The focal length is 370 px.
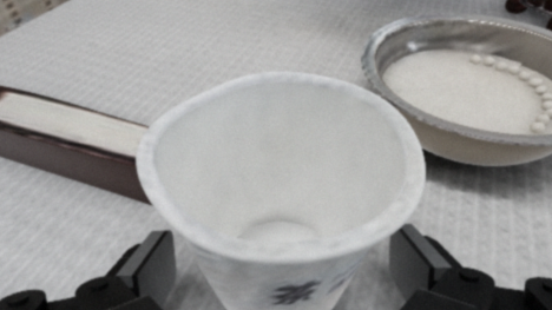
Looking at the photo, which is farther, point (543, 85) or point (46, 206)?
point (543, 85)

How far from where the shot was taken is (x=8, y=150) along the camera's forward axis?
21.0 cm

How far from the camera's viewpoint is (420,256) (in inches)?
4.51

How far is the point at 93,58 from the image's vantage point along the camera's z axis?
1.009 feet

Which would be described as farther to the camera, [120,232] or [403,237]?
[120,232]

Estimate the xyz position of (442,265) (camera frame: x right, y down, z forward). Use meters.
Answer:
(0.049, 0.032, 0.108)

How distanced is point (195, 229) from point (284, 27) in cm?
28.7

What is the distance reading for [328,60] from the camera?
29.4 cm

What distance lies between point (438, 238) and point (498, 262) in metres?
0.026

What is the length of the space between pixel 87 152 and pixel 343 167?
0.121 meters

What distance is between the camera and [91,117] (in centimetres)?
19.8

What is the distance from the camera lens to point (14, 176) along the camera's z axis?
0.693 feet

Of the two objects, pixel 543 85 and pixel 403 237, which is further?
pixel 543 85

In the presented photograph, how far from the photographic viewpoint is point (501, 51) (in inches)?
10.04

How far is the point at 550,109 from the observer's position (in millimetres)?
210

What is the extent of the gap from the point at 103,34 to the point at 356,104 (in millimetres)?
296

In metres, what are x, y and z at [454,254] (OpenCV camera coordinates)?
(0.081, 0.045, 0.168)
